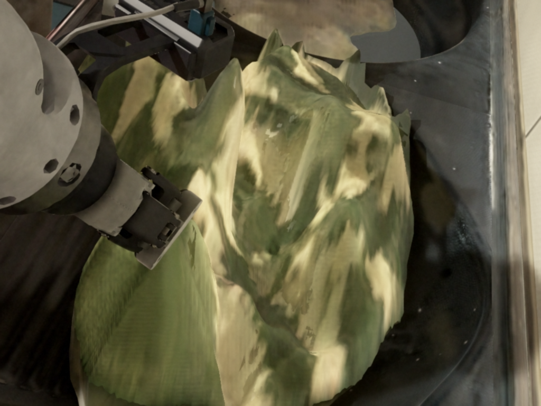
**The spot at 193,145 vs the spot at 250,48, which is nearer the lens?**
The spot at 193,145.

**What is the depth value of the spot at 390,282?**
About 493 mm.

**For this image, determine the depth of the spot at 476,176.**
About 540 mm.

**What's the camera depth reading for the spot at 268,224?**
About 515 mm.

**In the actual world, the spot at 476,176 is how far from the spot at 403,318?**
About 162 mm.

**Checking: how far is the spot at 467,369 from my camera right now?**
About 414 mm.

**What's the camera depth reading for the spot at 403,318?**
About 542 mm.

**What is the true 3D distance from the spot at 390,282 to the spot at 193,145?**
About 218 mm.

